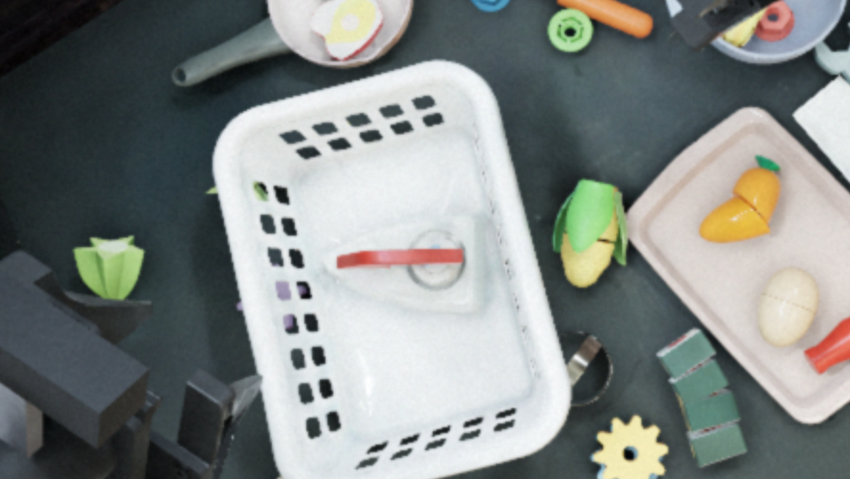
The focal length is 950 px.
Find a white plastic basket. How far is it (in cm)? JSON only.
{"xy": [406, 175], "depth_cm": 75.7}
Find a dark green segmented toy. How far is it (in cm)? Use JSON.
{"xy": [711, 449], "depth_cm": 68.8}
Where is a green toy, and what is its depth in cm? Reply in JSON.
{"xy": [581, 18], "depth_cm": 75.9}
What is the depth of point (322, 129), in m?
0.770
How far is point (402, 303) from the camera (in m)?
0.730
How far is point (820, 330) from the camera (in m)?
0.730
